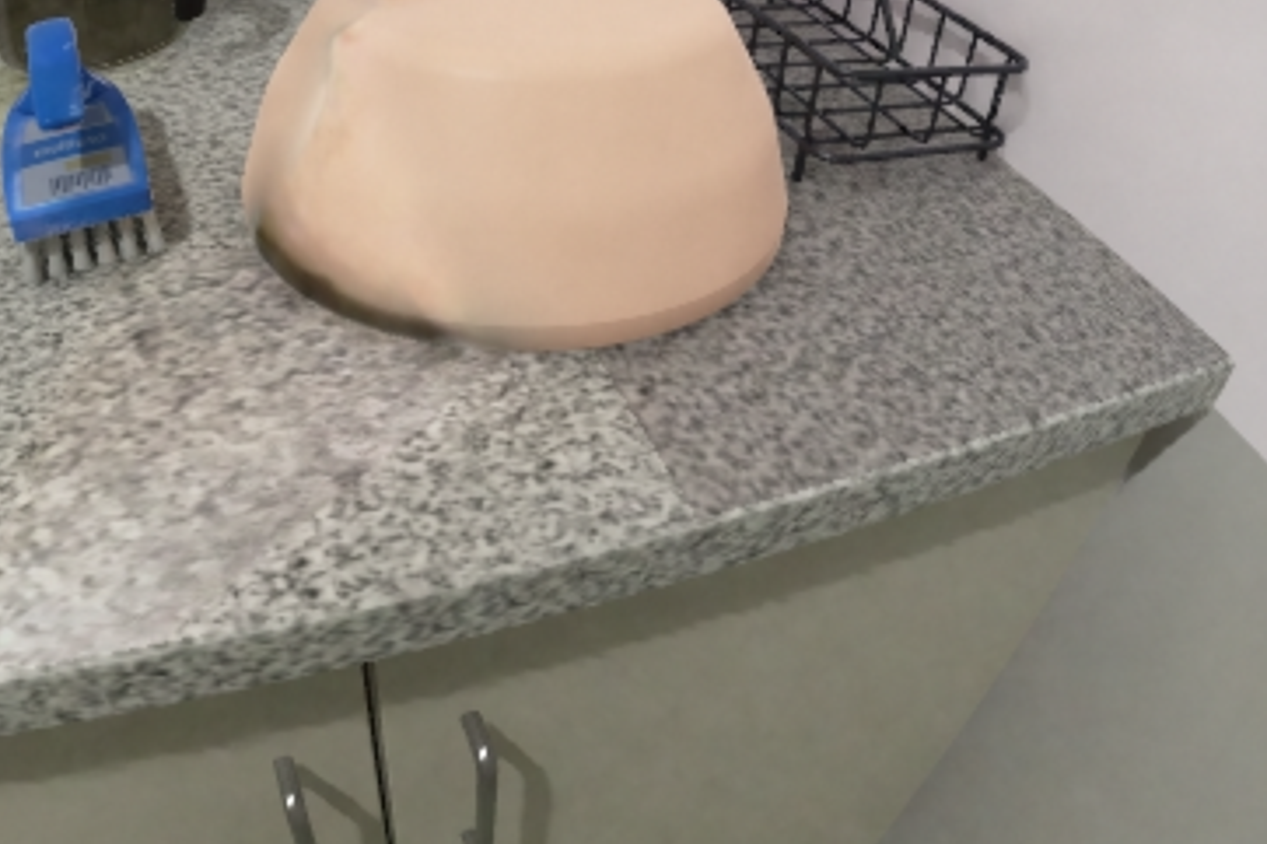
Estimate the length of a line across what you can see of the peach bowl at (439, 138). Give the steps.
Real span ≈ 22.9 cm
Opposite edges: (252, 143), (776, 143)
Span in pixels = 776 − 252 = 524 px
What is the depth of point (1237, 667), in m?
0.447
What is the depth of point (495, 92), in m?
0.380
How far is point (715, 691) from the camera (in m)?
0.481
